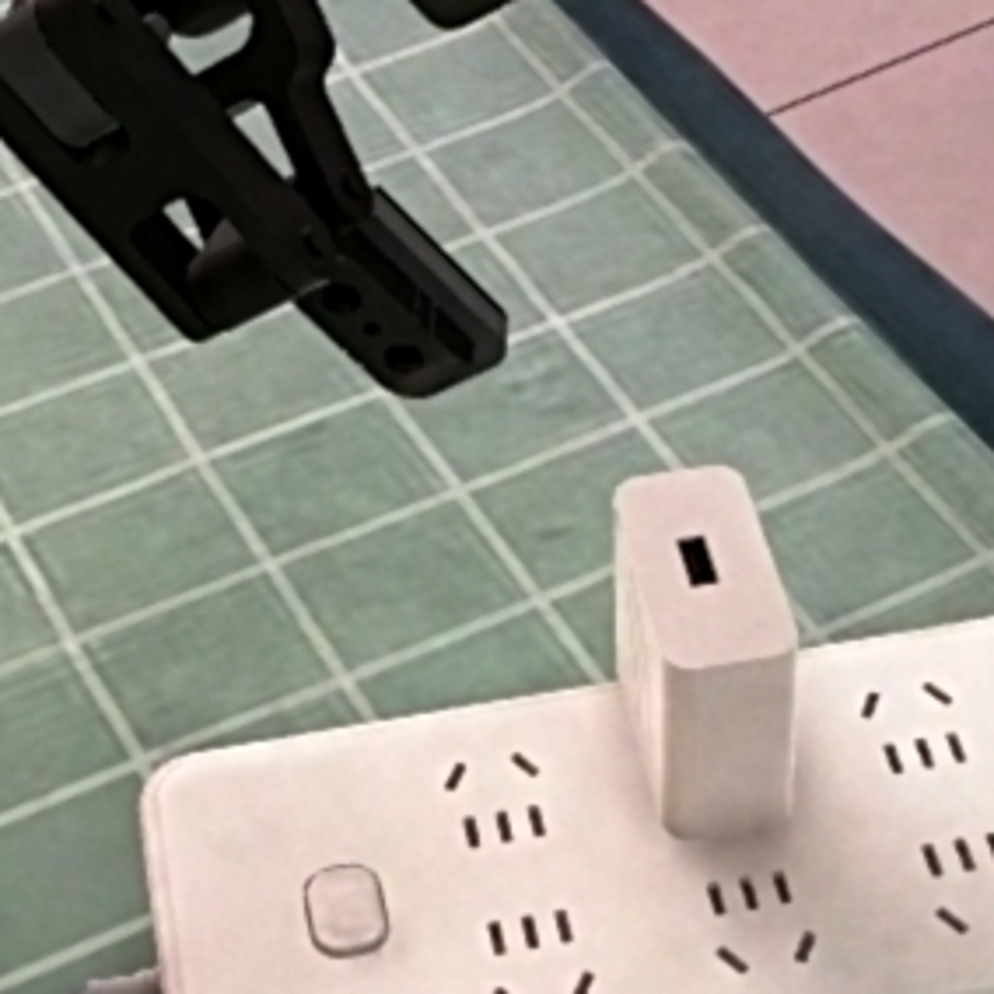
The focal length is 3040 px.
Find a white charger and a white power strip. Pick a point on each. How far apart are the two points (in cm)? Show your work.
White charger: pixel (673, 617), depth ≈ 55.8 cm
White power strip: pixel (446, 883), depth ≈ 57.5 cm
Gap across the image ≈ 6.7 cm
Depth gap = 57.5 − 55.8 = 1.7 cm
Distance = √(gap across the image² + depth gap²) = √(6.7² + 1.7²) = 6.9 cm
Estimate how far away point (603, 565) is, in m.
0.679
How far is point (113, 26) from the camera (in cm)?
42.0
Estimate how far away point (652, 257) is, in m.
0.758
